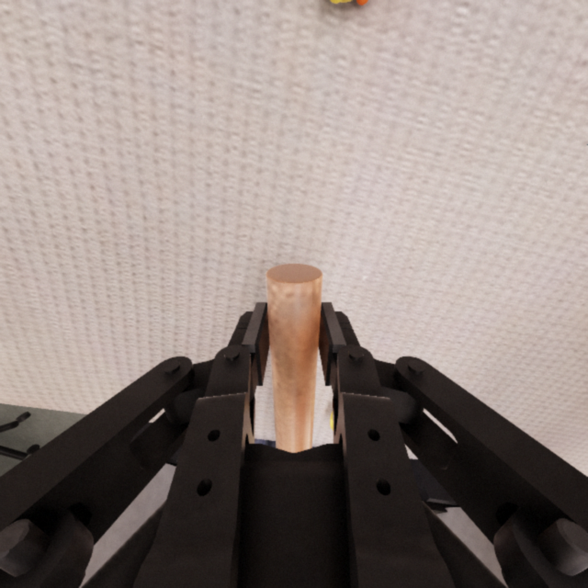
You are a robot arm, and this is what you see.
How far does the camera sit from pixel (91,537)? Reply in plain English.
About 47mm.
Can you estimate how far the brown wooden stick at (296,299) is from pixel (96,559)? Reply in plain English.
About 364mm.
Where along the depth axis is pixel (574,541), counting from the camera? Reply in plain English.
I'd estimate 36mm.
I'm trying to tell which is farther from the camera, pixel (485,495) or pixel (242,328). Reply in plain English.
Probably pixel (242,328).
